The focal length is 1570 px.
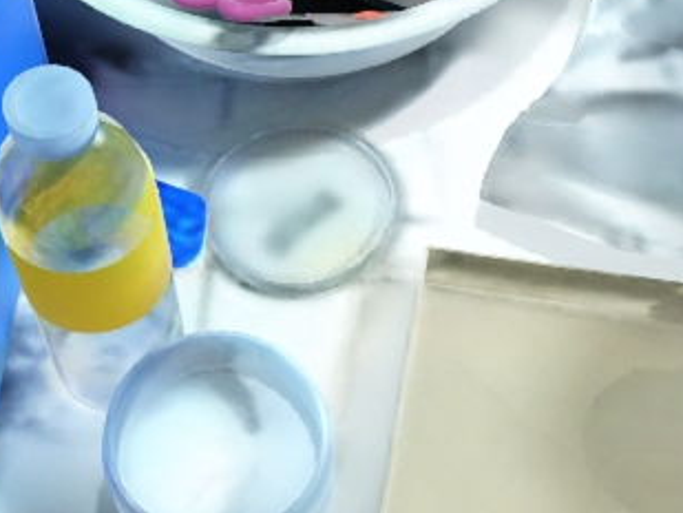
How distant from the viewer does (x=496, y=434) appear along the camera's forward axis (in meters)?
0.700

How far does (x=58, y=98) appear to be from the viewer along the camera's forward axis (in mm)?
546

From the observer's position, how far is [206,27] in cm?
70.4

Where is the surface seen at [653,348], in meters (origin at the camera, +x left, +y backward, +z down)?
(-0.144, -0.720, 0.042)

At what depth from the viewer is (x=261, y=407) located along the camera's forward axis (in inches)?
26.05

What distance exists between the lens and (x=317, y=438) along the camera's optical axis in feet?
2.146

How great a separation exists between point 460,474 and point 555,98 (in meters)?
0.178

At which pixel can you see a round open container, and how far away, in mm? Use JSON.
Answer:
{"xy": [195, 511], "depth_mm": 639}

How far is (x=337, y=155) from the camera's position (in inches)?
30.55

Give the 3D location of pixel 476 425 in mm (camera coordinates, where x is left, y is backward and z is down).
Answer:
(-60, -702, 76)

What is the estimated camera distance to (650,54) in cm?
71.7

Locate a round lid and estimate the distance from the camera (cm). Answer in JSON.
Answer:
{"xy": [281, 180], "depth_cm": 76.9}

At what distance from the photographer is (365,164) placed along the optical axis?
77.3 centimetres

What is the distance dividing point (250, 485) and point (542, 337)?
0.529ft
